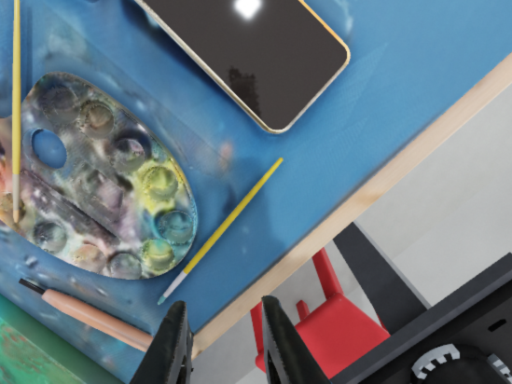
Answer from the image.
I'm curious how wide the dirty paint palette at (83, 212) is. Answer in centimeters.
Close to 17.7 cm.
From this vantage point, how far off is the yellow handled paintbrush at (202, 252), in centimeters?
Maybe 22.3 cm.
